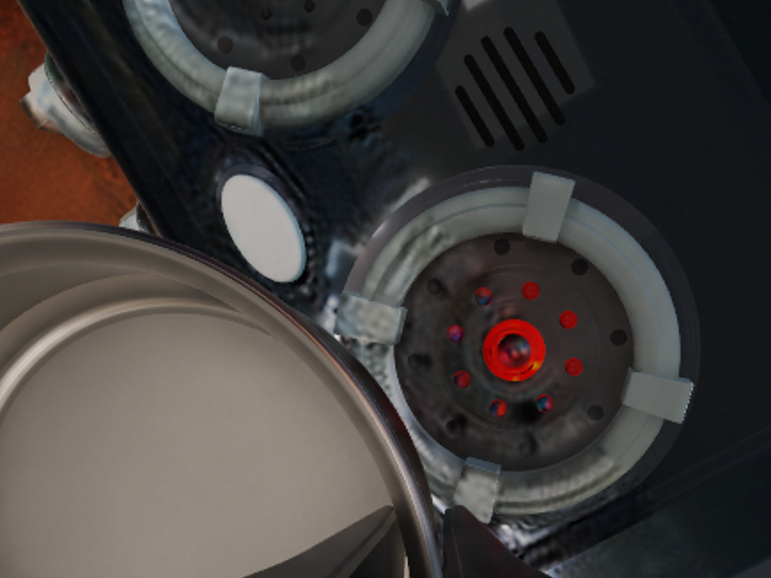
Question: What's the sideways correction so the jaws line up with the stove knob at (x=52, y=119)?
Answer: 10.8 cm left

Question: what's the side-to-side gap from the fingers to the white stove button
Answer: 4.1 cm left

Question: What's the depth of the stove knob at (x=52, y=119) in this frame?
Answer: roughly 20.0 cm

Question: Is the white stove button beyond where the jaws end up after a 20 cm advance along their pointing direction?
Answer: no

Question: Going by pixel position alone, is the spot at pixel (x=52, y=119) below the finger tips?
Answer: no

